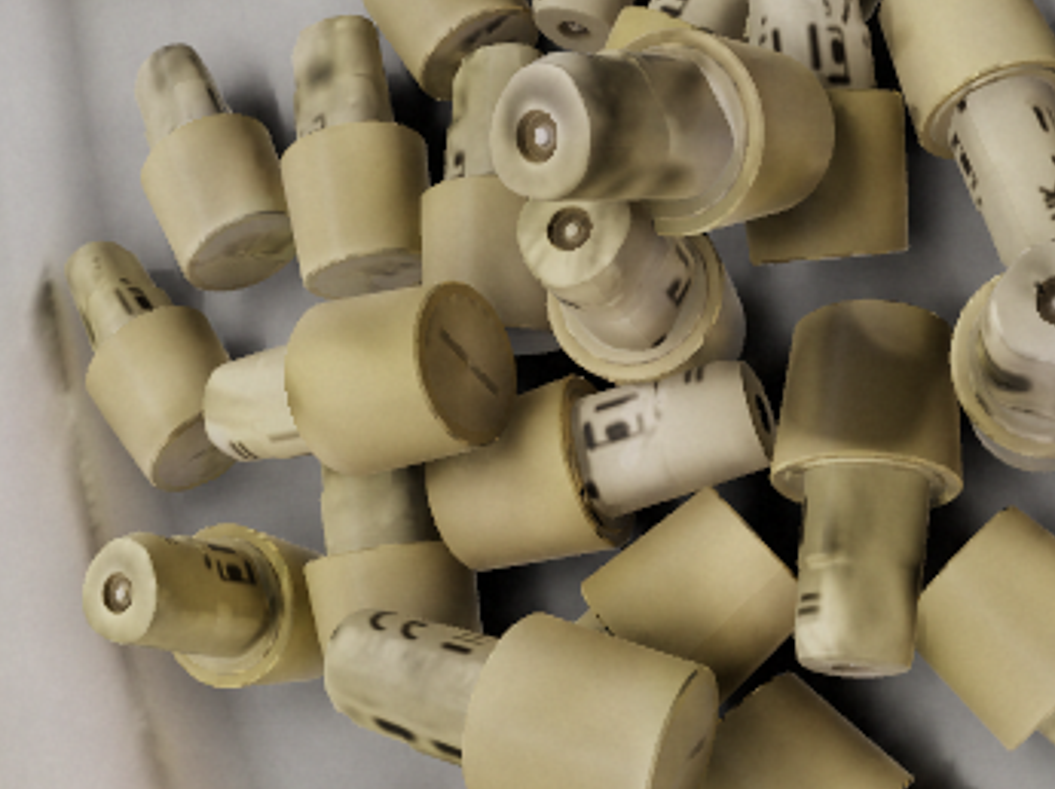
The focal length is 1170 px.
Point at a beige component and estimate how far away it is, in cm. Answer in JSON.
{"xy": [854, 448], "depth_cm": 11.7}
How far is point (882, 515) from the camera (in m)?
0.118
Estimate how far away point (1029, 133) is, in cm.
12.7
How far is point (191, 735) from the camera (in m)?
0.138
